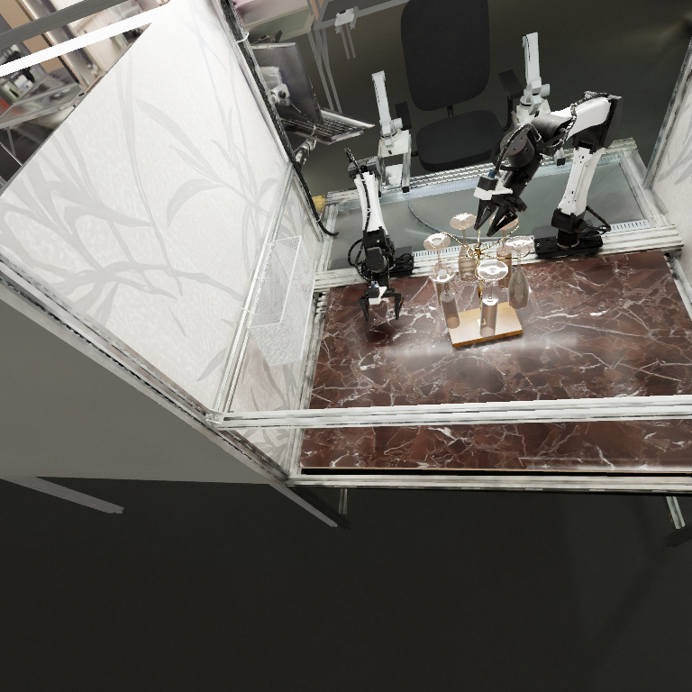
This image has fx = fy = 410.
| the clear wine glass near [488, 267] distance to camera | 1.00 metres |
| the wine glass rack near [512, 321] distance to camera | 1.27 metres |
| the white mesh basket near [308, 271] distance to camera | 1.30 metres |
